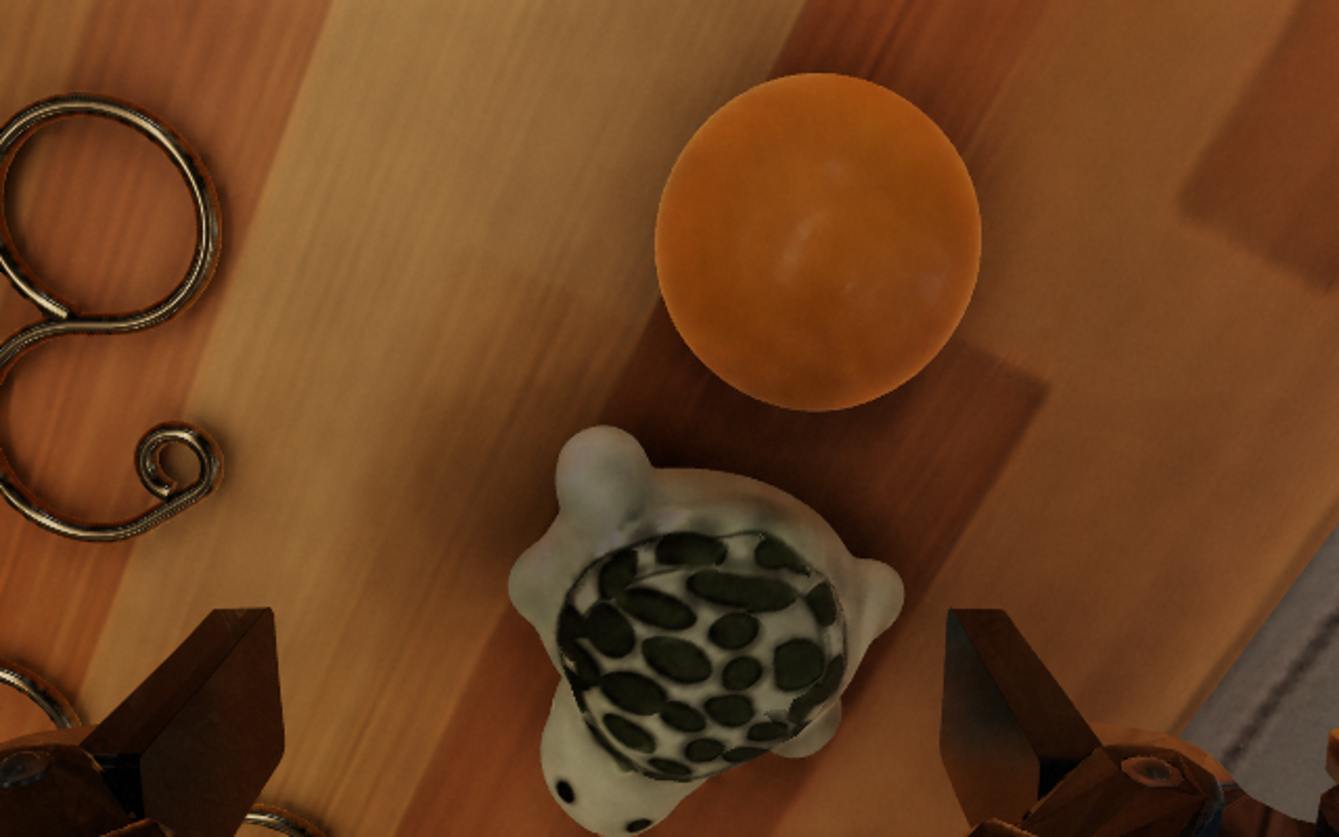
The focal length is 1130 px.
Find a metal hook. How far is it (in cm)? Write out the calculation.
Pixel: (28, 283)
Endpoints: (110, 94), (110, 334)
Size in pixels = 334 - 94 = 240 px
Actual size ≈ 3.5 cm
Depth = focal length × actual size / size in pixels = 1130 × 3.5 / 240 = 16.5 cm
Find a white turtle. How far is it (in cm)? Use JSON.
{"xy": [649, 580], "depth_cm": 15.5}
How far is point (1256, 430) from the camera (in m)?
0.175
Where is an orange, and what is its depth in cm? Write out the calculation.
Pixel: (773, 275)
Endpoints: (699, 359), (934, 124)
Size in pixels = √((934 - 699)² + (359 - 124)²) = 332 px
Actual size ≈ 4.0 cm
Depth = focal length × actual size / size in pixels = 1130 × 4.0 / 332 = 13.6 cm
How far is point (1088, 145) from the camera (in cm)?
16.3
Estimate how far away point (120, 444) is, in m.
0.182
